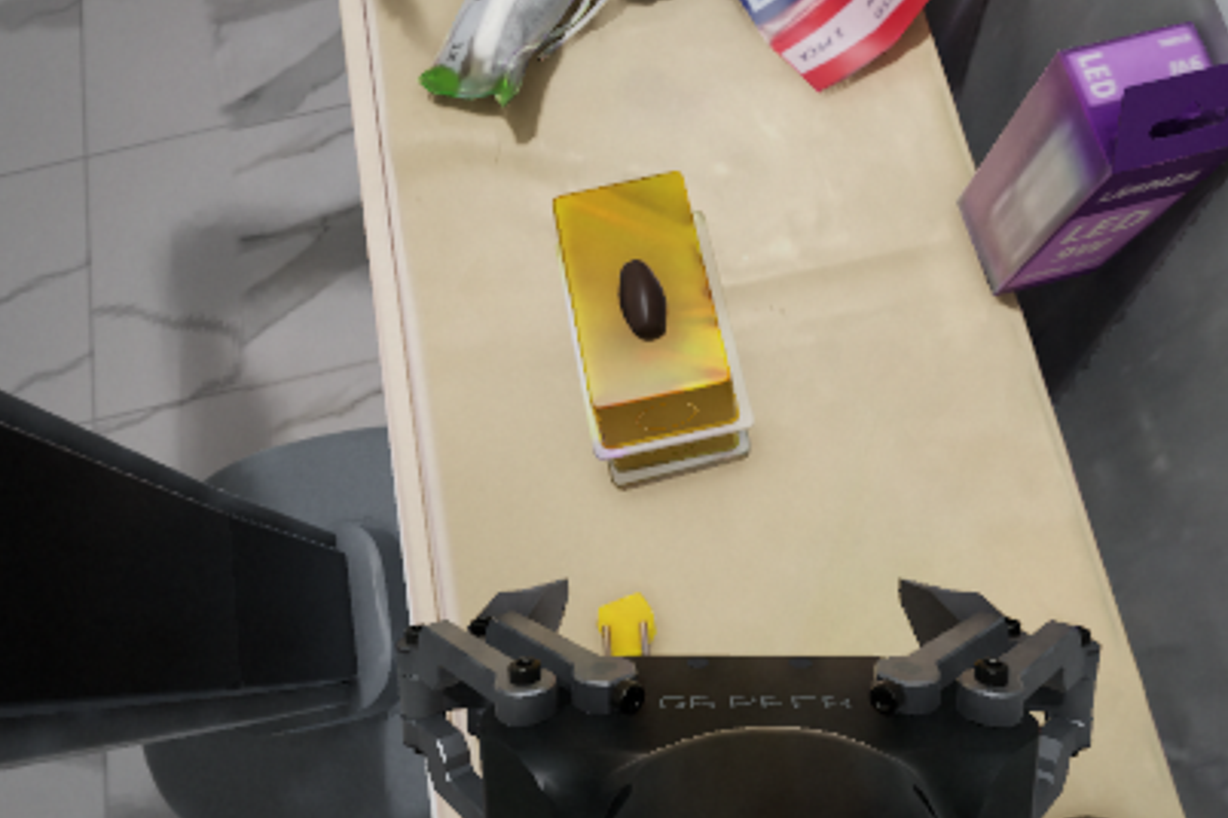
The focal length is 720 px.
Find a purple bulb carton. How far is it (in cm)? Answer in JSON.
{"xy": [1037, 206], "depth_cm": 32.3}
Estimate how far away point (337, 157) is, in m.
1.397
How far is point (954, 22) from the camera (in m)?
0.462
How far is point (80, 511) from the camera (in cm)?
43.7
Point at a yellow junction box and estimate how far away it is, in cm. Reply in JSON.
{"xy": [673, 370], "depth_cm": 27.1}
